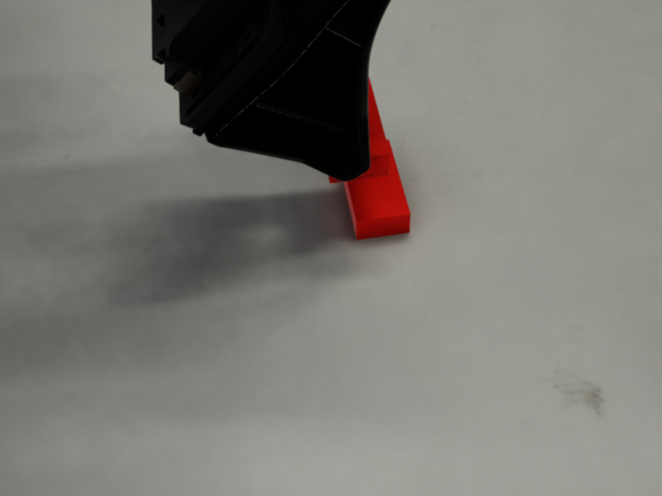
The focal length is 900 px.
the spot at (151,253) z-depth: 41 cm
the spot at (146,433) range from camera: 35 cm
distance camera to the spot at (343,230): 41 cm
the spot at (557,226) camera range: 41 cm
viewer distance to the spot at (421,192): 43 cm
